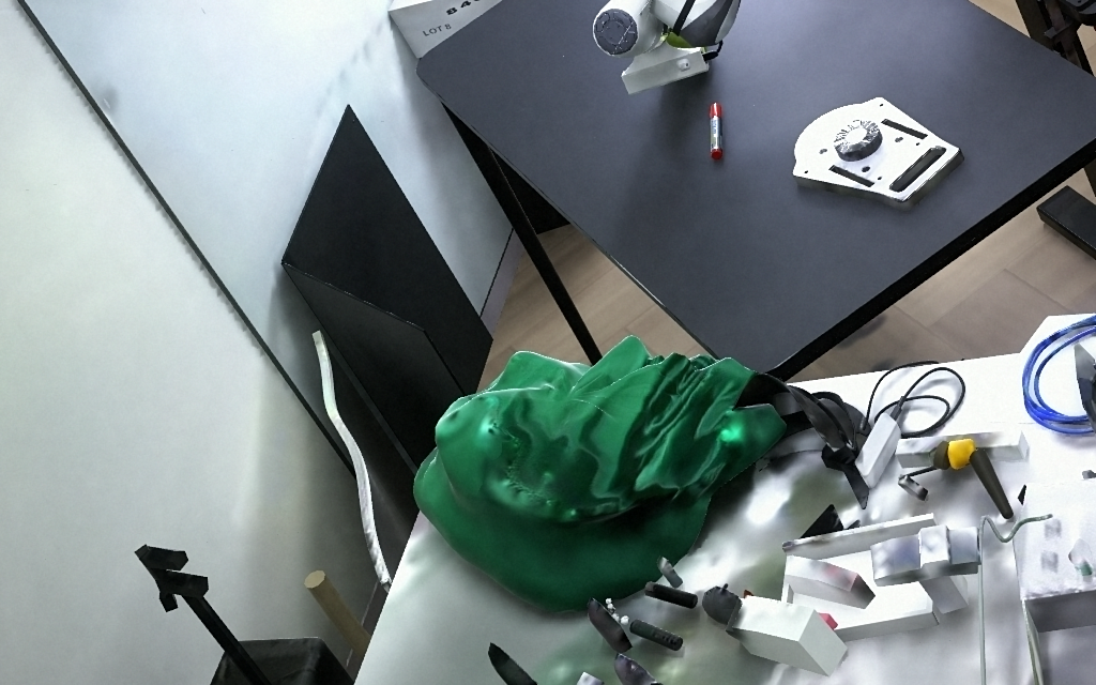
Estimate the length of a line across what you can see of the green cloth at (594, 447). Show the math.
True size: about 38.9 cm
Endpoints: (490, 576), (670, 354)
Size in pixels = sqrt((670 - 490)^2 + (576 - 354)^2) = 286 px
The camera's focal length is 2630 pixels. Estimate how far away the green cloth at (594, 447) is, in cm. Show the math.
Distance from the camera = focal length * true size / size in pixels = 2630 * 38.9 / 286 = 357.7 cm
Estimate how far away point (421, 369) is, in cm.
449.1
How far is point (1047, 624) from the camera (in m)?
3.125
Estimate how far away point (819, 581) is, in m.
3.291
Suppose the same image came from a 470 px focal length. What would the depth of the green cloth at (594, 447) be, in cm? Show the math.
Distance from the camera = focal length * true size / size in pixels = 470 * 38.9 / 286 = 63.9 cm
